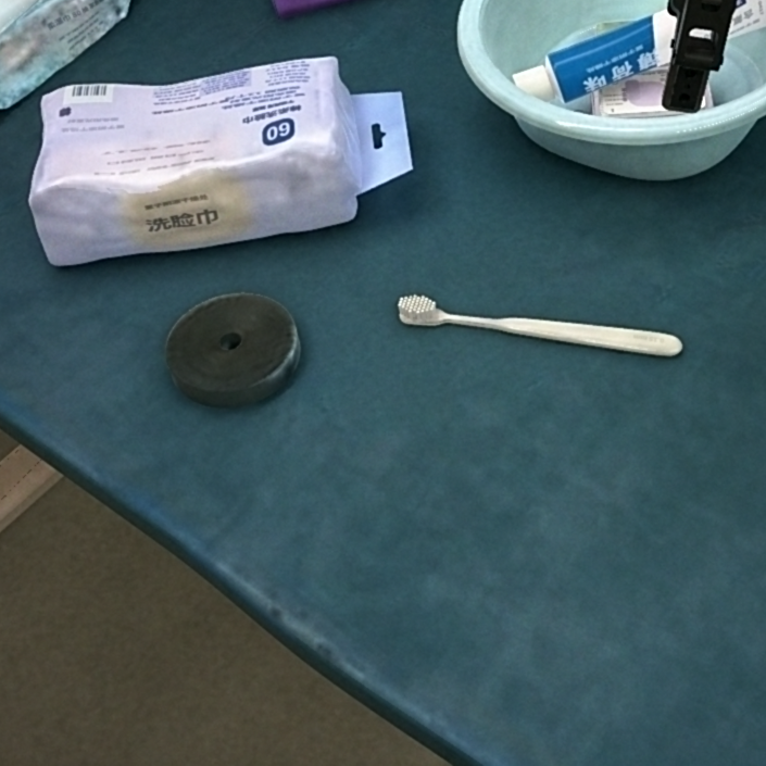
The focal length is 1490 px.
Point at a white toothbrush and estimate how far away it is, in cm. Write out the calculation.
Position in the image: (419, 306)
Edges: (398, 307), (681, 343)
Span in pixels = sqrt((681 - 398)**2 + (343 - 307)**2) = 285 px
Real span ~ 18.6 cm
Depth = focal length * real span / span in pixels = 1490 * 18.6 / 285 = 97.2 cm
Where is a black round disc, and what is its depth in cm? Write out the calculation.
Position in the image: (235, 342)
Edges: (168, 366), (297, 334)
Span in pixels = sqrt((297 - 168)**2 + (366 - 334)**2) = 133 px
Real span ~ 8.6 cm
Depth = focal length * real span / span in pixels = 1490 * 8.6 / 133 = 96.3 cm
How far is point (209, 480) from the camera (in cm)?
92.9
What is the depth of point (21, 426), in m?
0.975
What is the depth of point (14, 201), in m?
1.119
